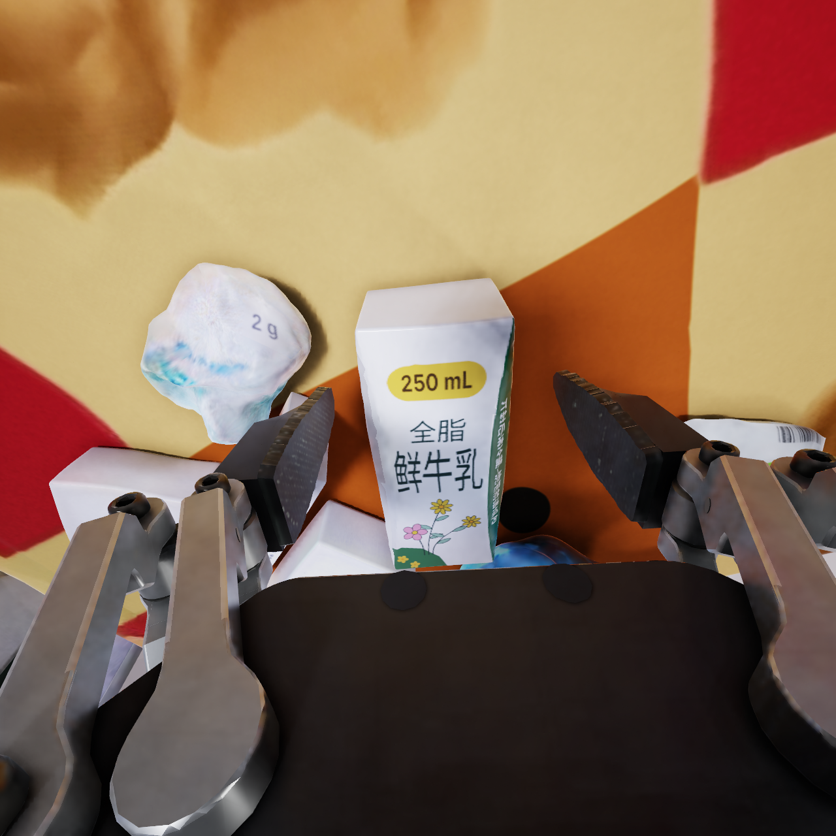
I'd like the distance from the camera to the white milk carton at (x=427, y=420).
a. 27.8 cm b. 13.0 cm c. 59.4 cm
b.
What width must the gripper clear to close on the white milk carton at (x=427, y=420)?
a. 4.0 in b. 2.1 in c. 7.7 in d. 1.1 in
b.
